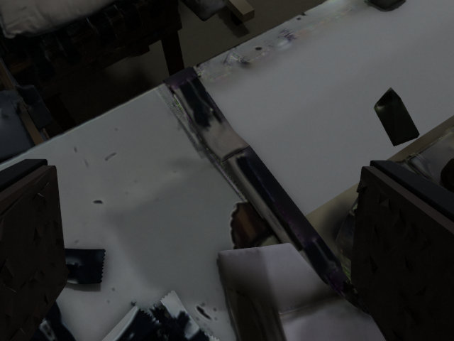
Q: Based on the wrist camera image, which vertical direction must the end effector shift to point directly at the spot at pixel (282, 282)? -> Down
Estimate the distance from the fingertips to the spot at pixel (408, 162). (in centimetres) -> 14.9 cm
Give me the depth of the spot at pixel (282, 282). (in centimetres) -> 33.3 cm
how far sideways is the spot at pixel (315, 216) from the tool tip
(in centimetres) -> Right 9.9 cm
How far must I push the gripper forward so the fingertips line up with the spot at pixel (315, 216)? (in centimetres) -> 31.5 cm
